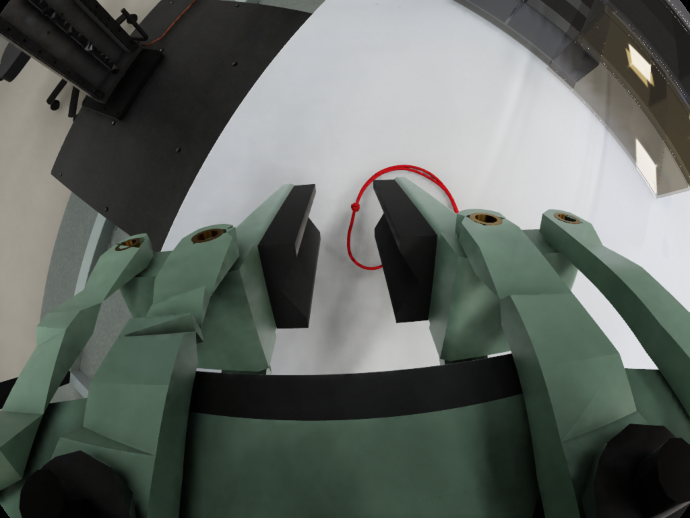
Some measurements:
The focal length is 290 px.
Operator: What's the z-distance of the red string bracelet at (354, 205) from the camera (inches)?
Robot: ~4.8 inches
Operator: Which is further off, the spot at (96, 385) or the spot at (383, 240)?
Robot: The spot at (383, 240)
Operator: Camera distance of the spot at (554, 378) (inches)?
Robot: ~0.7 inches
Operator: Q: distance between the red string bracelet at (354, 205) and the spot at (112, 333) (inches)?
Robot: ~43.4 inches
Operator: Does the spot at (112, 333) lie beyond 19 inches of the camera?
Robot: Yes
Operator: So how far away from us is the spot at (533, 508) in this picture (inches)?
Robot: ~0.5 inches
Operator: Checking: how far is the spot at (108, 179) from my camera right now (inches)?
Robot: ~16.5 inches
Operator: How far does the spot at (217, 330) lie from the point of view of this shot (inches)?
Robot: ~2.0 inches
